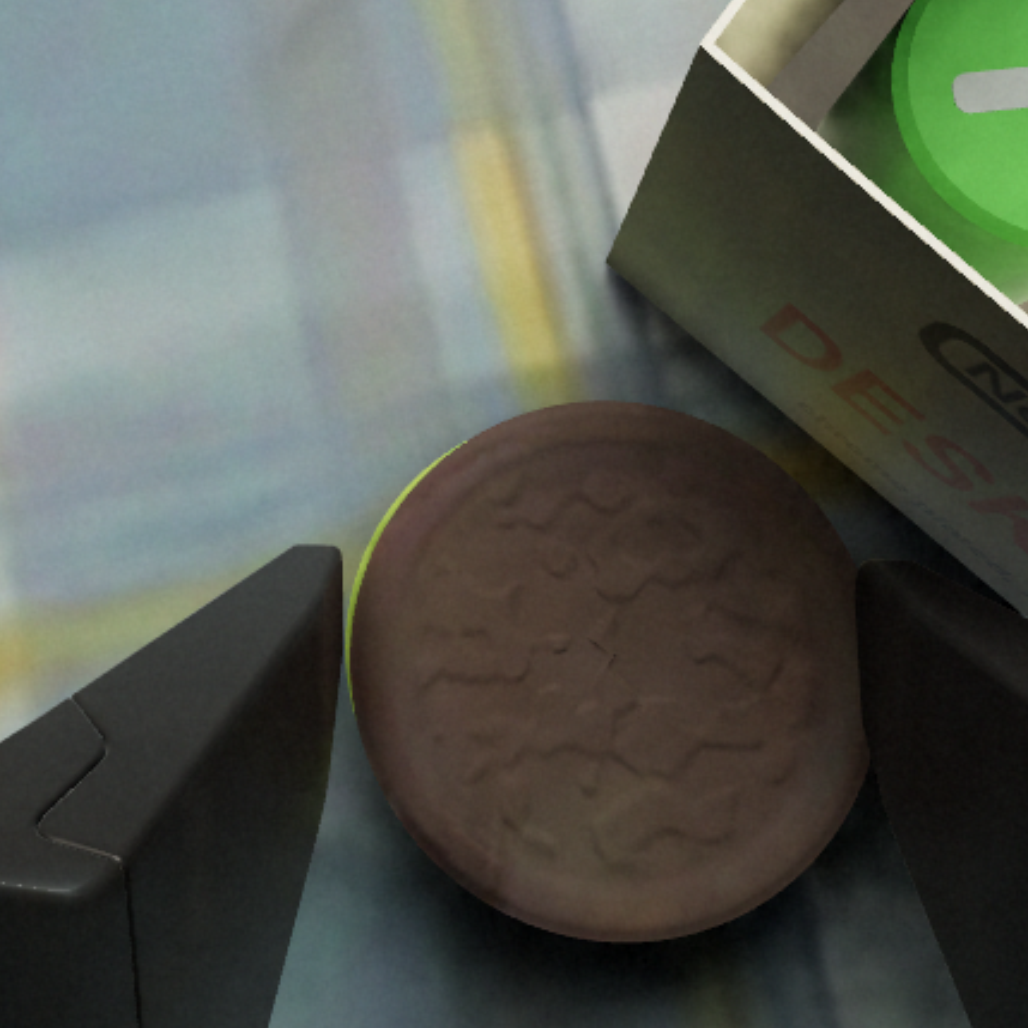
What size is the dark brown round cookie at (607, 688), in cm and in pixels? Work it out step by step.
Real size ~ 4.4 cm
Edges: (586, 402), (627, 941)
Size in pixels = sqrt((627 - 586)**2 + (941 - 402)**2) = 541 px
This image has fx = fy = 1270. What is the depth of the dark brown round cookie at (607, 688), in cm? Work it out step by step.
Depth = focal length * real size / size in pixels = 1270 * 4.4 / 541 = 10.3 cm
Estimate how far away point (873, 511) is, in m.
0.13
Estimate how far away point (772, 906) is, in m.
0.12
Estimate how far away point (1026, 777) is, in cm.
7.9
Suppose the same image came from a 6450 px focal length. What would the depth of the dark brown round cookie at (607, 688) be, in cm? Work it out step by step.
Depth = focal length * real size / size in pixels = 6450 * 4.4 / 541 = 52.5 cm
